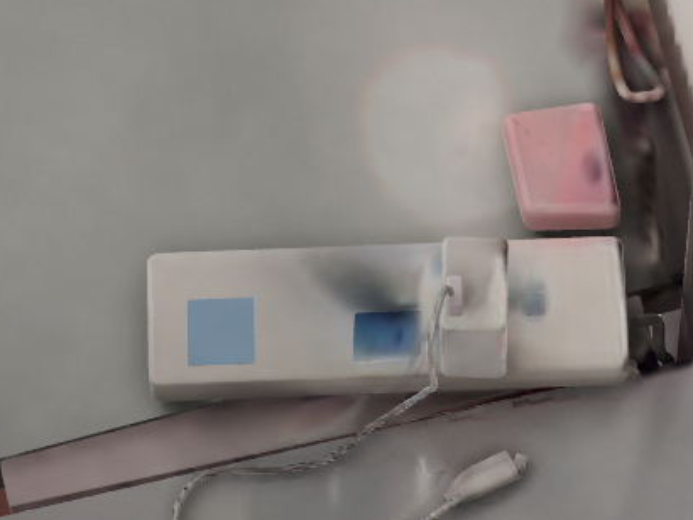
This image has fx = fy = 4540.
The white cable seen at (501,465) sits 2.03 m from the camera.
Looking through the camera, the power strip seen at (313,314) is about 2.04 m away.
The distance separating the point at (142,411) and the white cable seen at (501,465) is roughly 0.16 m.
